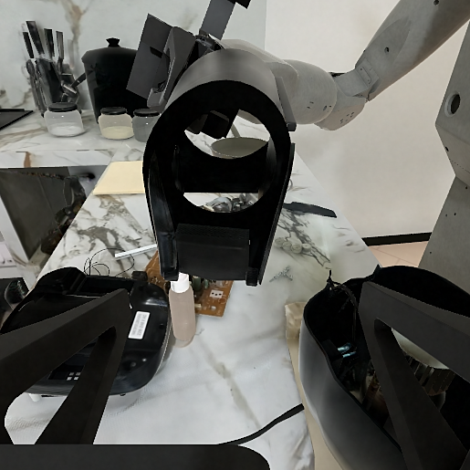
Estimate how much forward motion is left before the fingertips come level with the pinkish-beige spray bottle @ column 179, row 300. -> around 0.223 meters
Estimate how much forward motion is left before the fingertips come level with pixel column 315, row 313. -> around 0.162 meters
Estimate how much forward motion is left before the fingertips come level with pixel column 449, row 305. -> around 0.173 meters
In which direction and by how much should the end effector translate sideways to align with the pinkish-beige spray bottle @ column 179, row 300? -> left by 0.082 meters
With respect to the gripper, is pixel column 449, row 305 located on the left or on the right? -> right
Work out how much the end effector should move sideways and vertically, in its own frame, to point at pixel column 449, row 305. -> right by 0.218 meters, then down by 0.137 meters
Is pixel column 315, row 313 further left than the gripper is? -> nope
